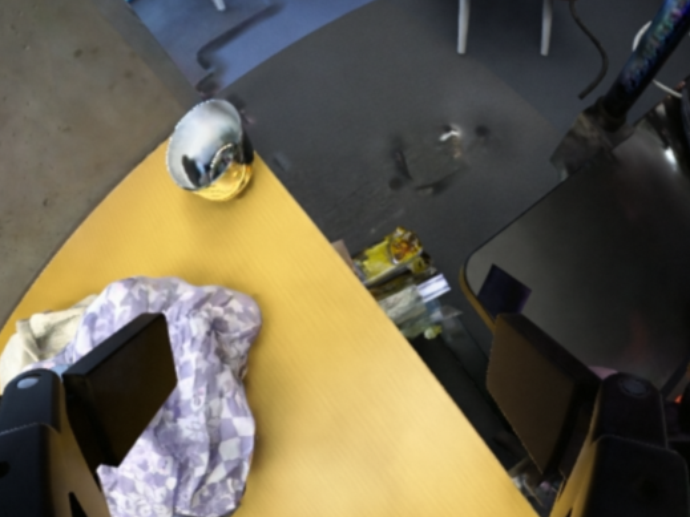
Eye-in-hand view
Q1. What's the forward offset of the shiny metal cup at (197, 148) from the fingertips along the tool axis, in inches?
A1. Roughly 9.7 inches ahead of the tips.

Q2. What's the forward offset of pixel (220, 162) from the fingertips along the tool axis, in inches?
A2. Roughly 10.3 inches ahead of the tips.

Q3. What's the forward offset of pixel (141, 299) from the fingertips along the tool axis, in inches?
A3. Roughly 5.0 inches ahead of the tips.

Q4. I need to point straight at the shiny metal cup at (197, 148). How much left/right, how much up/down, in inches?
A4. 5.4 inches to the left and 3.3 inches up to line up with the shiny metal cup at (197, 148).

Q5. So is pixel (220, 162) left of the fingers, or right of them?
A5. Going by the photo, left.

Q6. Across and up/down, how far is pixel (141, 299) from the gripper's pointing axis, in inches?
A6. The sideways and vertical offset from the gripper's axis to pixel (141, 299) is 5.5 inches to the left and 1.2 inches down.

